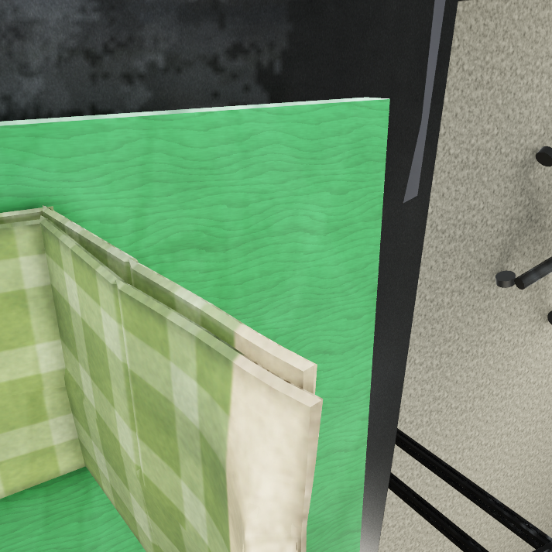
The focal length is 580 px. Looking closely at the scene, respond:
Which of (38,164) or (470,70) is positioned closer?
(38,164)

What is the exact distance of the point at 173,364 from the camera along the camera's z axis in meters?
0.152

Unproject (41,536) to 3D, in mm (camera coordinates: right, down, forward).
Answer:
(-122, 135, 290)

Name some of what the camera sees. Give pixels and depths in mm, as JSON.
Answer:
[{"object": "green plaid cloth", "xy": [54, 370], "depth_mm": 255}]

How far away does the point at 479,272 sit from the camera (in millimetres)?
1746

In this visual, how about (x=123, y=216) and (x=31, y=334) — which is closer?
(x=31, y=334)

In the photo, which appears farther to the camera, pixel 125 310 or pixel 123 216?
pixel 123 216

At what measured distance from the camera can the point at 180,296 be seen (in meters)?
0.153

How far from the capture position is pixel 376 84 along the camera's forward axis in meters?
0.417

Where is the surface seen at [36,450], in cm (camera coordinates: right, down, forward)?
(-11.2, 8.2, 26.4)

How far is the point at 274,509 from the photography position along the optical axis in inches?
4.52

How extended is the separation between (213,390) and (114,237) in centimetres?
15.1

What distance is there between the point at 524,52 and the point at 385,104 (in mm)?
1452

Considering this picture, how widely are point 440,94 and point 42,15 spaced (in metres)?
0.287

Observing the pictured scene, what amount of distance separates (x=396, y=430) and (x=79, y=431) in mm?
356

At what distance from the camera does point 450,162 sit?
1542 mm

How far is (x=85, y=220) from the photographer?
257 mm

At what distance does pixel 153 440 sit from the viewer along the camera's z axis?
17.7 centimetres
